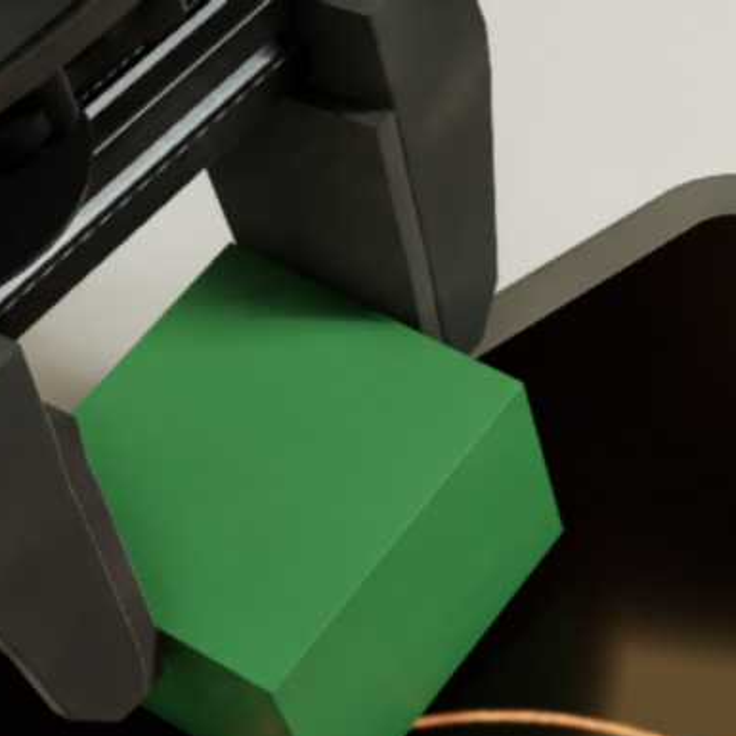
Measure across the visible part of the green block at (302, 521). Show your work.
True size ~ 4.4 cm
Endpoints: (109, 372), (470, 651)
Size in the image = sqrt((470 - 109)**2 + (651 - 372)**2) = 456 px
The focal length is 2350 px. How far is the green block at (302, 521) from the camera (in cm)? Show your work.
Depth = focal length * true size / size in the image = 2350 * 4.4 / 456 = 22.7 cm
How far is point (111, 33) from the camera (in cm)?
18.2
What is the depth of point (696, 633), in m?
0.24
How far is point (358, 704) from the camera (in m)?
0.22
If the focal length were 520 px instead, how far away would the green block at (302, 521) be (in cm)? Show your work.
Depth = focal length * true size / size in the image = 520 * 4.4 / 456 = 5.0 cm
